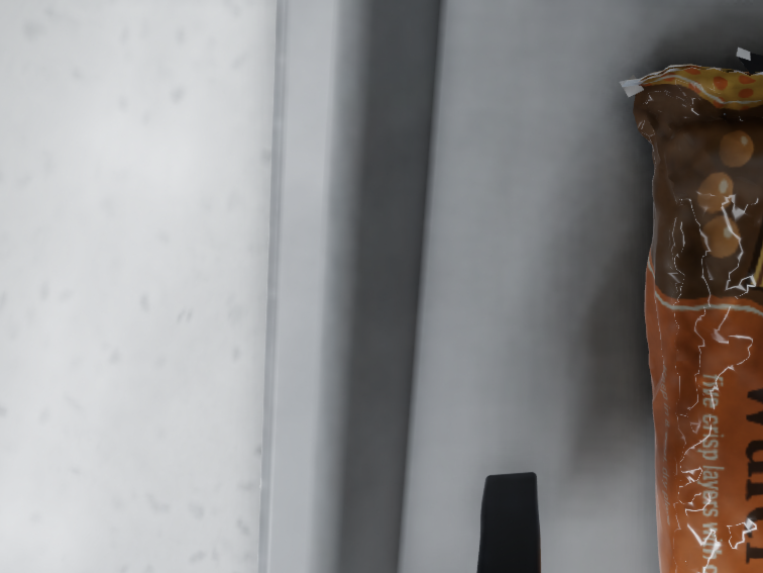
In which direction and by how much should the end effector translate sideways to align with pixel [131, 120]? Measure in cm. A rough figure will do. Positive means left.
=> +9
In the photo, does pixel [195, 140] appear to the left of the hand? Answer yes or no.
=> yes
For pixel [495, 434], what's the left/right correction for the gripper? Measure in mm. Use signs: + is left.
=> +37
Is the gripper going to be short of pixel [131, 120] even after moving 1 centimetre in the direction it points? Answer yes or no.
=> yes
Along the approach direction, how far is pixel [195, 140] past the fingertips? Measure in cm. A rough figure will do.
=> 2
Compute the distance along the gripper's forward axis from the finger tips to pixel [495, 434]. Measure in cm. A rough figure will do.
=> 2
